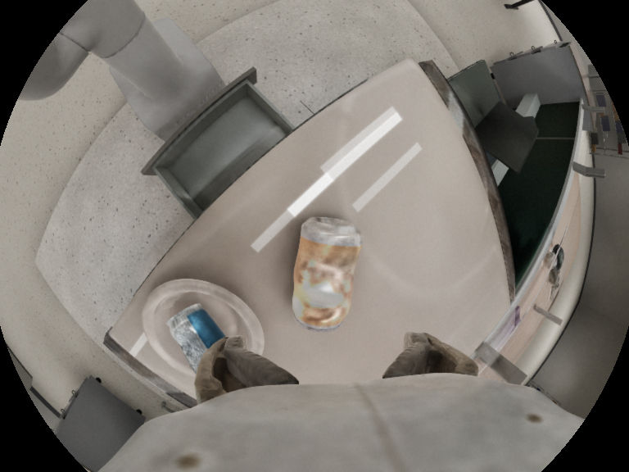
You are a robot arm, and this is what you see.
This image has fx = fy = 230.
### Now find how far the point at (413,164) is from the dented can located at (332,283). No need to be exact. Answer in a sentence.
The distance separating the dented can located at (332,283) and the point at (413,164) is roughly 18cm.

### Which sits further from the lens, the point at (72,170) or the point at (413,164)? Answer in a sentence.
When the point at (413,164) and the point at (72,170) are compared by camera distance, the farther is the point at (72,170).

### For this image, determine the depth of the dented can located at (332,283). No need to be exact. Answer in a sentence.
From where the picture was taken, the dented can located at (332,283) is about 20cm away.

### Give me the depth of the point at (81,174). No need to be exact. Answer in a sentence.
The z-distance from the camera to the point at (81,174) is 76cm.

